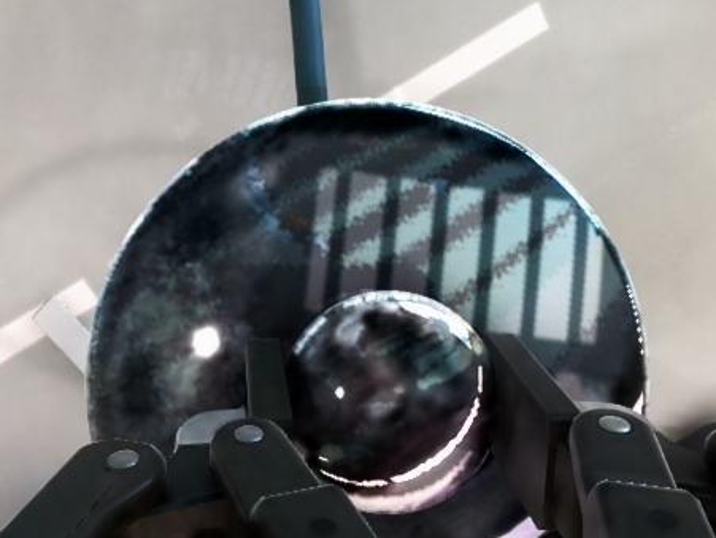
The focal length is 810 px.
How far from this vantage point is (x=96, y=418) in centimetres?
17.5

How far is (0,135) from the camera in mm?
260

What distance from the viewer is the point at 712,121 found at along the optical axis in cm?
35.8

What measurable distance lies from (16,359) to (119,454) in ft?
0.648

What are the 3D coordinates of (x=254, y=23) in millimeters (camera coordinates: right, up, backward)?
(-36, 86, -276)

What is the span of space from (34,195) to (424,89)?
14.8 centimetres

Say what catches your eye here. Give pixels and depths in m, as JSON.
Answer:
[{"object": "thin flat strip", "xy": [59, 316], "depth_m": 0.287}]

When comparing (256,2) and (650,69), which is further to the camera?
(650,69)

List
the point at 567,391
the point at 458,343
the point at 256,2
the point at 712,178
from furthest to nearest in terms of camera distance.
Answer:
the point at 712,178
the point at 256,2
the point at 567,391
the point at 458,343

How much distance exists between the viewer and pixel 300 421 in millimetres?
158

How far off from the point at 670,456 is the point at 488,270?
60 mm

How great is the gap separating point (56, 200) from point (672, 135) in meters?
0.251

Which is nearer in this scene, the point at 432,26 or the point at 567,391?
the point at 567,391

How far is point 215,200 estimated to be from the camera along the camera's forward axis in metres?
0.175

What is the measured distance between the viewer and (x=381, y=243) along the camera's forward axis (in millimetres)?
178

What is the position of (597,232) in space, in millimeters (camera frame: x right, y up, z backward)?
(54, 8, -190)

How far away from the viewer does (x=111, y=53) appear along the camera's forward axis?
263 millimetres

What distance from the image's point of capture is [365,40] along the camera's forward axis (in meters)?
0.292
